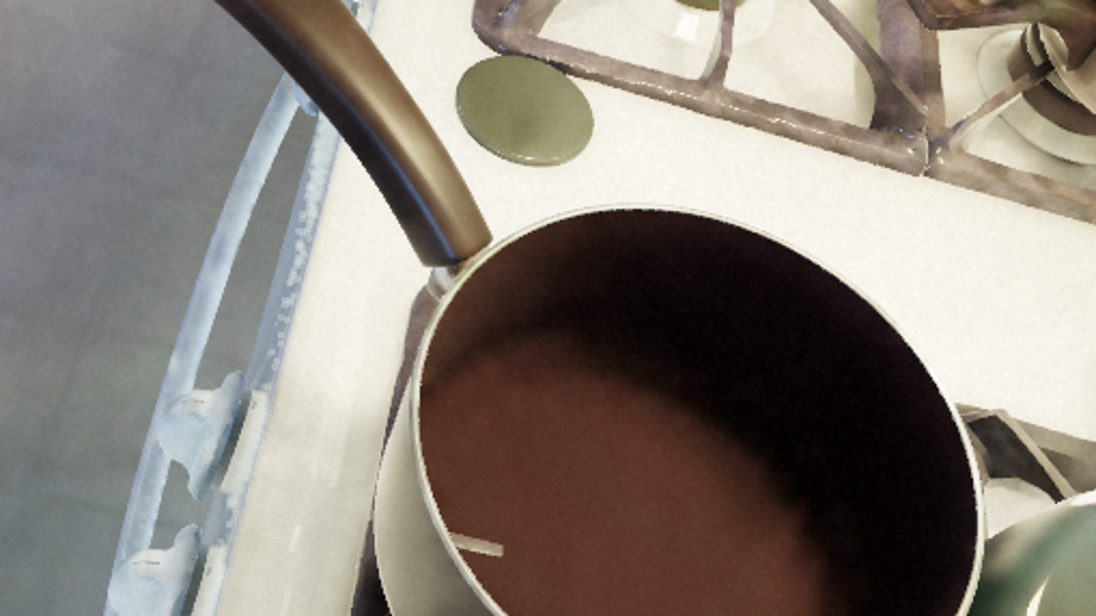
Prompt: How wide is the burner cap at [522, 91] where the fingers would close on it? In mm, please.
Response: Approx. 67 mm.

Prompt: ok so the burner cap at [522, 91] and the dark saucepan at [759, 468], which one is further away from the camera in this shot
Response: The burner cap.

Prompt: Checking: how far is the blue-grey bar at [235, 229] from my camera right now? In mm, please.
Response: Approx. 742 mm.

